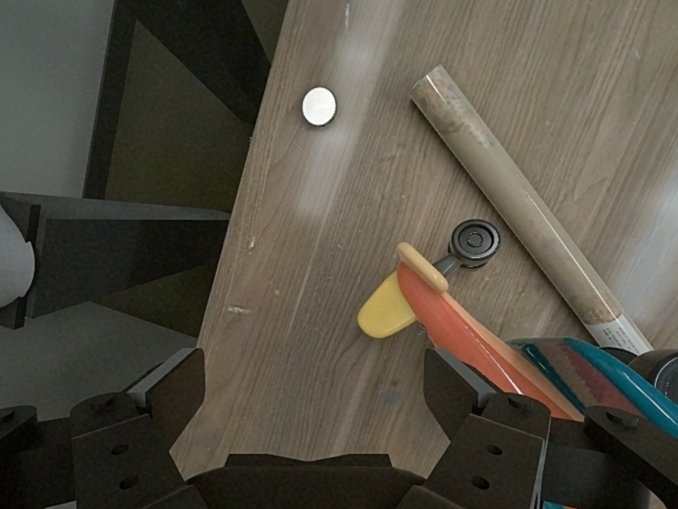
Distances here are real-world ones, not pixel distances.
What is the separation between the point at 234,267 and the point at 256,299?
49 millimetres

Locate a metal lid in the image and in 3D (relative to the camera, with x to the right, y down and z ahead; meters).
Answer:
(321, 101), at (-0.022, -0.163, 0.342)

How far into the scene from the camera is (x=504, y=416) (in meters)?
0.07

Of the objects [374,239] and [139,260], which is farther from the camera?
[139,260]

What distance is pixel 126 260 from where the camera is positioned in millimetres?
545

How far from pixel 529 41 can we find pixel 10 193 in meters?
0.71

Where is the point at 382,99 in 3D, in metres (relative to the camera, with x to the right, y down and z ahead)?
(0.045, -0.168, 0.353)

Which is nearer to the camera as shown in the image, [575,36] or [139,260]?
[575,36]

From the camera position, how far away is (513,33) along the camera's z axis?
347 mm

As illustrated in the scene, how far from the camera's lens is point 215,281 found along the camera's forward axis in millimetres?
375

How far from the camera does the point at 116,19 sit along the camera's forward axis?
1078mm

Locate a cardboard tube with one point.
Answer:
(492, 183)

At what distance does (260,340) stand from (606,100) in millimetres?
469

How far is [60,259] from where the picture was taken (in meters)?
0.41

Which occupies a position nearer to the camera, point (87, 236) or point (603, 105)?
point (603, 105)

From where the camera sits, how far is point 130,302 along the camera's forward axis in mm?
1272

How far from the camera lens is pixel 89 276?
465 millimetres

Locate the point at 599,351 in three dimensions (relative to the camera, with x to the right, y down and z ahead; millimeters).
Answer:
(134, 52, 167)

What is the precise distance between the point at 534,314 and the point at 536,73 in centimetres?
26.4
